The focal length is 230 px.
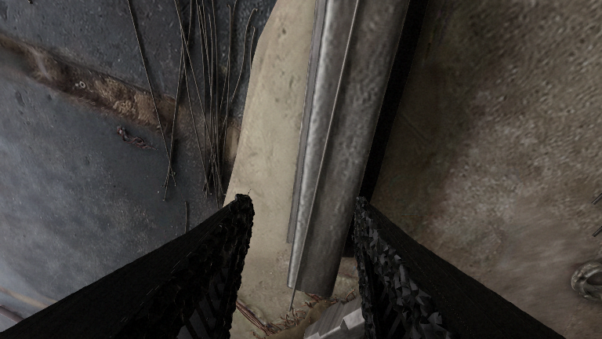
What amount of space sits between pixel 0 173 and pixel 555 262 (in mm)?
784

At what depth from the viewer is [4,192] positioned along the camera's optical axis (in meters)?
0.436

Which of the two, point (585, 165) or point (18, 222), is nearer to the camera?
point (585, 165)

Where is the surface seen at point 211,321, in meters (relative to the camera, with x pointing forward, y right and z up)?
(0.074, -0.029, -0.049)

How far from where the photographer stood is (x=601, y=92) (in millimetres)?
136

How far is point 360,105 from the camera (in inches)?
4.38

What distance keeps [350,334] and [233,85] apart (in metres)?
0.297

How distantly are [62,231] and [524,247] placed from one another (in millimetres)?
710

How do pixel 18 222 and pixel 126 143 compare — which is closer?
pixel 126 143

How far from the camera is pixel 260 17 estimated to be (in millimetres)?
254

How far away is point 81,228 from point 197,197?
278 mm

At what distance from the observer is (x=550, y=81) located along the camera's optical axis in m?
0.139

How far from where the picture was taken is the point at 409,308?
0.167ft

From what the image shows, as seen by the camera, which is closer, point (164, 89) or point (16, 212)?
point (164, 89)

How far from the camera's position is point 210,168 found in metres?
0.346

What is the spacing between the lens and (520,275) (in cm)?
19.2

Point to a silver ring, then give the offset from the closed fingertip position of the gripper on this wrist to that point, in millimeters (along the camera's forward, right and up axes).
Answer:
[576, 277], offset (78, 213, -67)

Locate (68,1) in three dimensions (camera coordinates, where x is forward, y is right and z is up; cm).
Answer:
(27.7, -28.0, 20.2)

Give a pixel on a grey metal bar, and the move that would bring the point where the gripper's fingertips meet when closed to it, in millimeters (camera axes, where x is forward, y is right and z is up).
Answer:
[358,128], offset (15, 28, 38)
